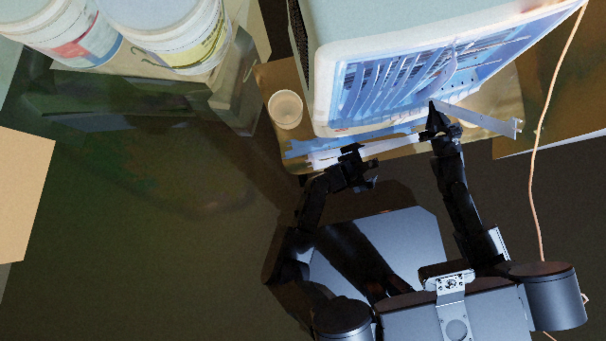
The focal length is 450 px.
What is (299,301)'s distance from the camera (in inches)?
40.30

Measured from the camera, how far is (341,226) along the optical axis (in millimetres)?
1955

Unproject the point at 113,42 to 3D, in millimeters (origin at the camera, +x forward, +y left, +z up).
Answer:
(1492, 631, 427)

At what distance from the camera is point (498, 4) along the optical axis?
0.76 metres

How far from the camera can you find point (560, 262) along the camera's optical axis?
2.945ft

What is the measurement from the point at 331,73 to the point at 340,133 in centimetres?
66.3

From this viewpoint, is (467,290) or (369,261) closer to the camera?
(467,290)

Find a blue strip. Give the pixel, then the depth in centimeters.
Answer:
(299, 152), 162.5 centimeters

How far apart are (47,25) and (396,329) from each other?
114.7cm

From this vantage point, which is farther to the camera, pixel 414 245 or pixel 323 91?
pixel 414 245

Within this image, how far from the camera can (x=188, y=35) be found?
121.7 centimetres

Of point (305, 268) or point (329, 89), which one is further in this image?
point (305, 268)

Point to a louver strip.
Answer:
[509,126]

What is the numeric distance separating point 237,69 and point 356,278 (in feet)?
3.28

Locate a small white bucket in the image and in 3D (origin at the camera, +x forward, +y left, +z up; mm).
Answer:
(291, 104), at (1643, 43, 241)

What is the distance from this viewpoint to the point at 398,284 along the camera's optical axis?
66.03 inches

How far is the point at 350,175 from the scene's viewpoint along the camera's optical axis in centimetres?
128.6

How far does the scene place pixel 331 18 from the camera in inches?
30.07

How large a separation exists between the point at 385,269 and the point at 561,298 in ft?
3.70

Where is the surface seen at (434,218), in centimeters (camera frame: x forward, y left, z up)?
(194.7, -56.9, -20.7)
